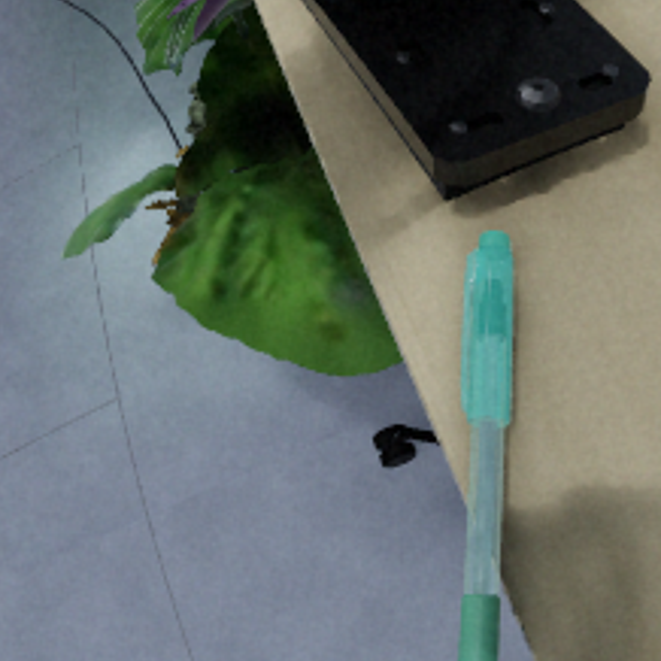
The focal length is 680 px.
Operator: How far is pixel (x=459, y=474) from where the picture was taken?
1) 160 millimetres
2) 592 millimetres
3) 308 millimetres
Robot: 1)
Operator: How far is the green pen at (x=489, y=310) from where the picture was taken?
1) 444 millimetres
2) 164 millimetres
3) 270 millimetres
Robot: 2)
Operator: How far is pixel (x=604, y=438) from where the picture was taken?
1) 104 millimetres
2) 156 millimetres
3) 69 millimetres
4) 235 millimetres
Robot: 2)
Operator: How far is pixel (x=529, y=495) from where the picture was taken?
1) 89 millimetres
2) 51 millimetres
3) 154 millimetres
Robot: 3)
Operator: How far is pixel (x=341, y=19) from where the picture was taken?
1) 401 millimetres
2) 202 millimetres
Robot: 2)
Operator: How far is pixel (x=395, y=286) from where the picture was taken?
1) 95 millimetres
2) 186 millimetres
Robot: 2)
